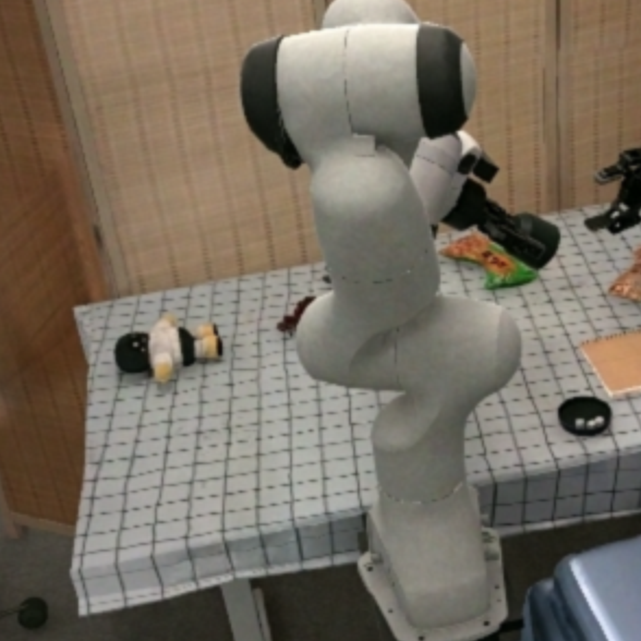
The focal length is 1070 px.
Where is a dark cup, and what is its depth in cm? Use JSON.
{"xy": [539, 225], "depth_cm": 156.1}
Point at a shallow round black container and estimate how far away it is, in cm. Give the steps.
Position in the image: (589, 410)
Edges: (558, 416), (612, 416)
Size in pixels = 612 - 558 = 54 px
True size: about 8.1 cm
Depth = focal length * true size / size in pixels = 1070 * 8.1 / 54 = 160.5 cm
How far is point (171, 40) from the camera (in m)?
1.84
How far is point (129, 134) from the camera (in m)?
1.89
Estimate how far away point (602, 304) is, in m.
1.88
